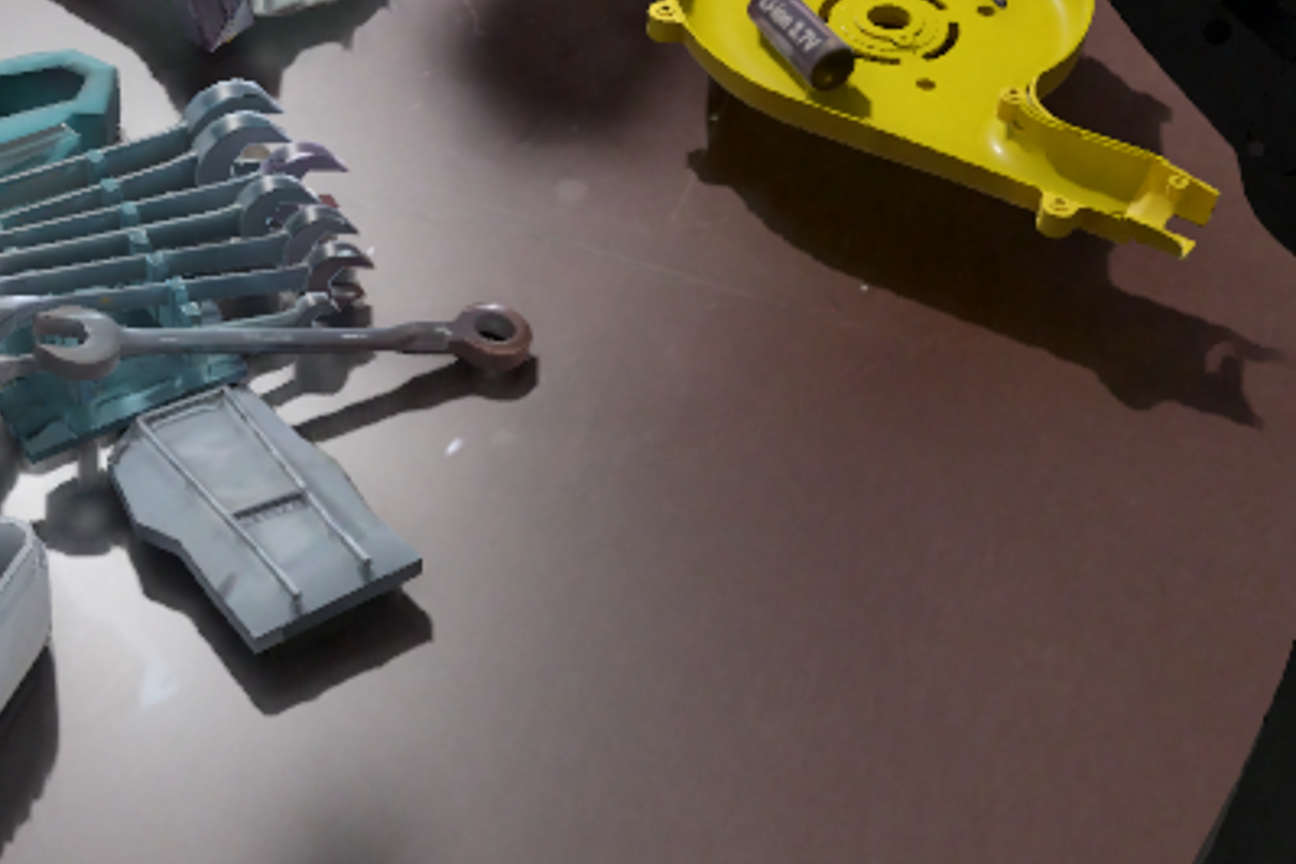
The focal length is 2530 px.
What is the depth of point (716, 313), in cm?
83.4
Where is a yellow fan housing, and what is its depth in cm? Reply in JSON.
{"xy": [1115, 190], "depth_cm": 84.1}
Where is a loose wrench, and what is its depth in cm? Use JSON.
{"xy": [485, 355], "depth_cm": 80.1}
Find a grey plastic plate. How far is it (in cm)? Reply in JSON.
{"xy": [232, 518], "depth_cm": 73.2}
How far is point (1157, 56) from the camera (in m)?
0.544
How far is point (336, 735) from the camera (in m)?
0.699
